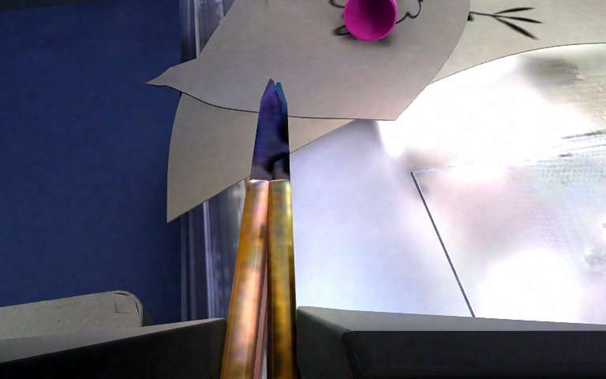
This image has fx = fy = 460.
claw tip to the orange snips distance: 27 millimeters
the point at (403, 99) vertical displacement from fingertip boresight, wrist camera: up: 63 millimeters
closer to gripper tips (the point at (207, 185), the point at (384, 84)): the point at (207, 185)
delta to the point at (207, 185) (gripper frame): left: 43 millimeters / up: 14 millimeters / forward: 153 millimeters
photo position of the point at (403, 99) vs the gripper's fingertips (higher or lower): higher
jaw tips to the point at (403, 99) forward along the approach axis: 201 millimeters
